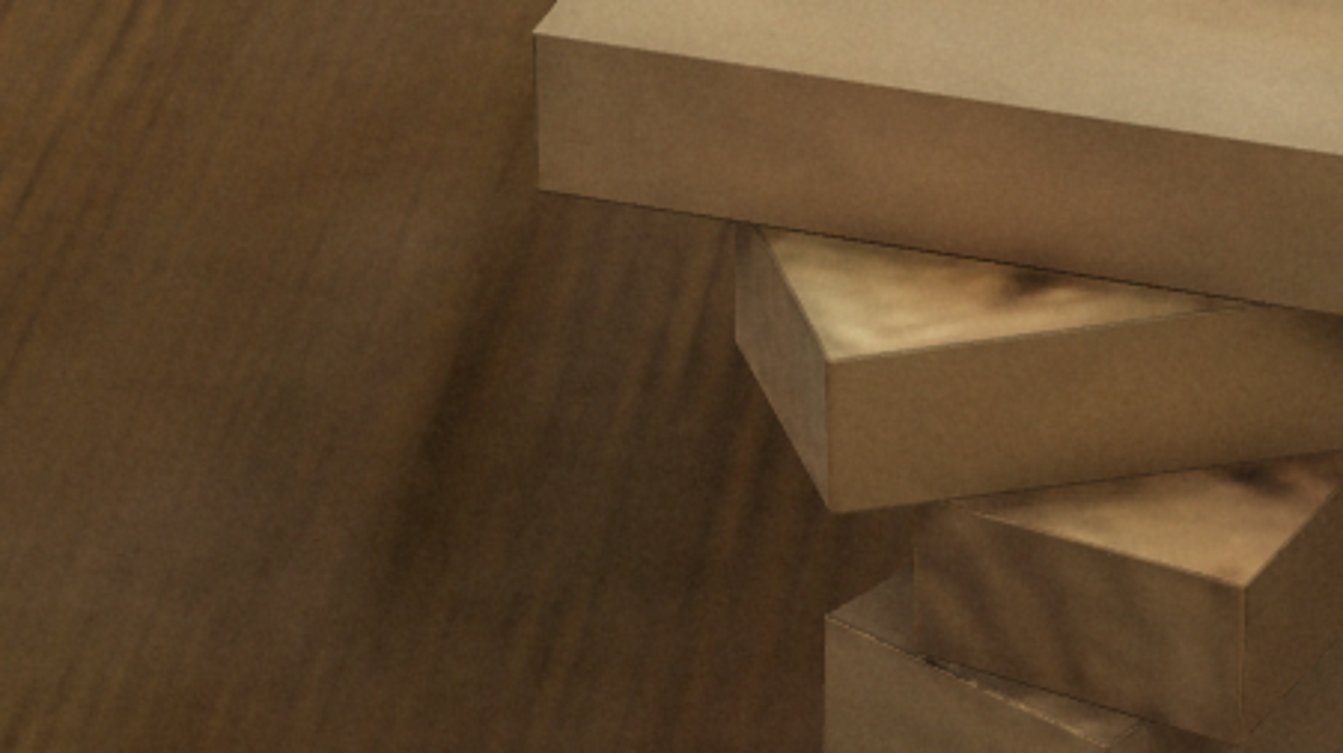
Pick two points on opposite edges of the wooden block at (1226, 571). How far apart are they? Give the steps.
Actual size ≈ 2.2 cm
Edges: (1213, 467), (1247, 738)
Apparent size = √((1247 - 1213)² + (738 - 467)²) = 273 px
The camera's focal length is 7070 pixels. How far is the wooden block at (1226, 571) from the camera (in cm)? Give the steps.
Depth = focal length × actual size / apparent size = 7070 × 2.2 / 273 = 57.0 cm
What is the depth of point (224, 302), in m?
0.708
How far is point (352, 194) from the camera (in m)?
0.729
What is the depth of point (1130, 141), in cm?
55.1
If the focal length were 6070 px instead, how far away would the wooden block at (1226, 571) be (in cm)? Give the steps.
Depth = focal length × actual size / apparent size = 6070 × 2.2 / 273 = 48.9 cm
